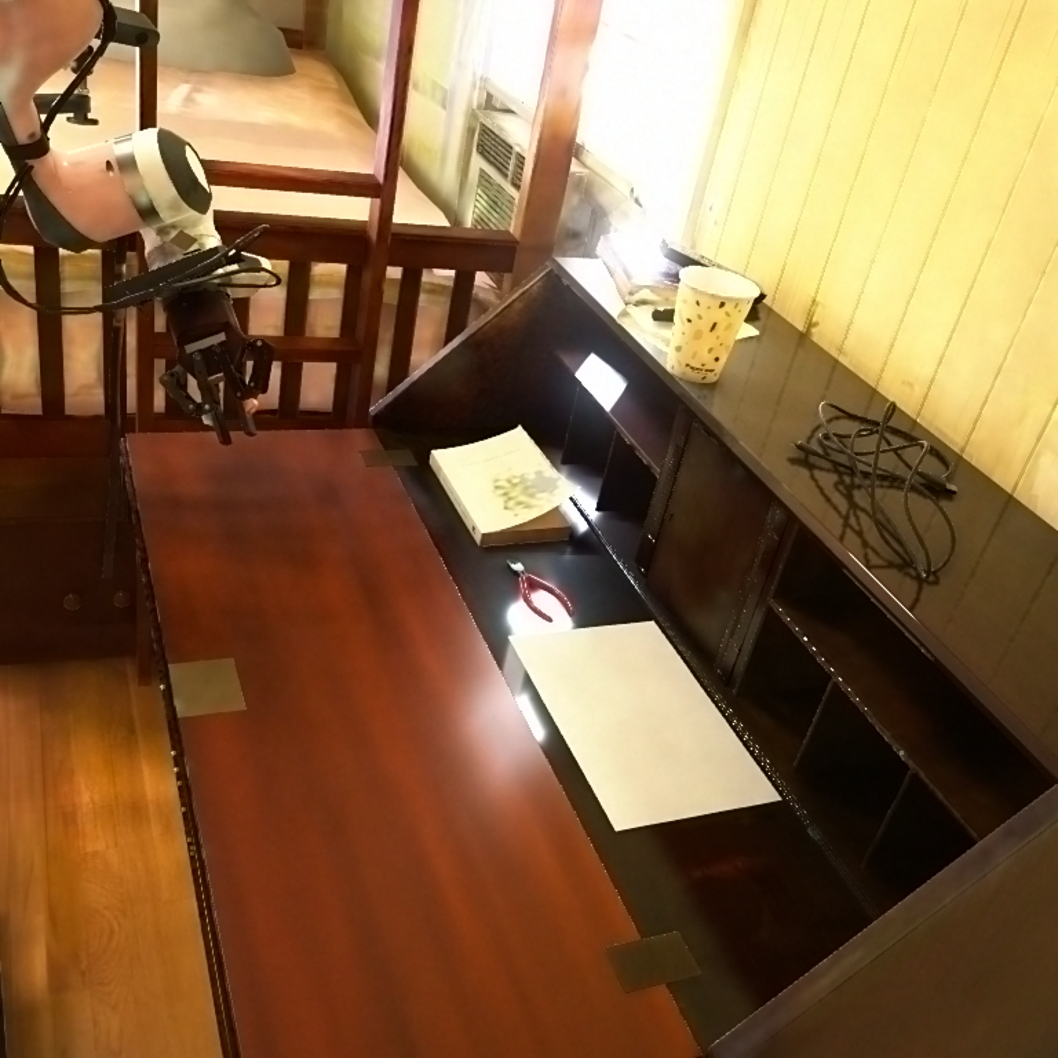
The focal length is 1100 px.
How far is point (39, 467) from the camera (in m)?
2.151
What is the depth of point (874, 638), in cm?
109.2
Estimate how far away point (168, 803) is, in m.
1.943
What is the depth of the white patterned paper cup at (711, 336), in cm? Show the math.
True span ~ 13.0 cm
Edges: (705, 382), (721, 270)
Apparent span = sqrt((721 - 705)**2 + (382 - 270)**2) = 113 px
Distance from the camera = focal length * true span / apparent span = 1100 * 13.0 / 113 = 126.5 cm
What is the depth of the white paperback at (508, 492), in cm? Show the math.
True span ~ 14.2 cm
Edges: (456, 507), (563, 477)
Apparent span = sqrt((563 - 456)**2 + (507 - 477)**2) = 111 px
Distance from the camera = focal length * true span / apparent span = 1100 * 14.2 / 111 = 140.7 cm
